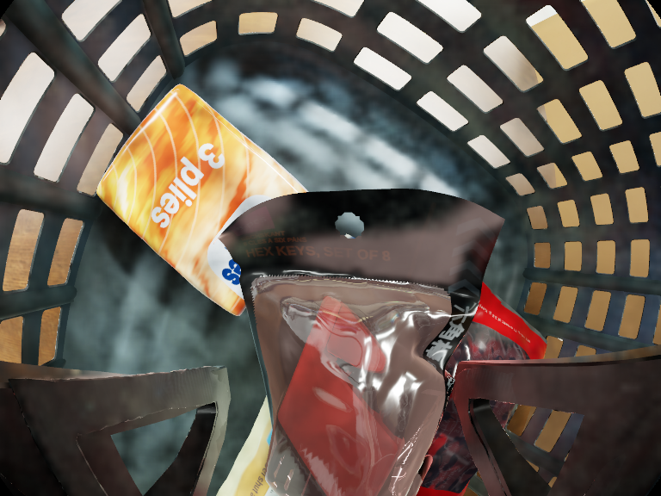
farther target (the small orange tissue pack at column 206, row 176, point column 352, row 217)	point column 352, row 217
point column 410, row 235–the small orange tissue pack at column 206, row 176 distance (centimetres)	6.4
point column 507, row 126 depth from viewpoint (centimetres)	20.5
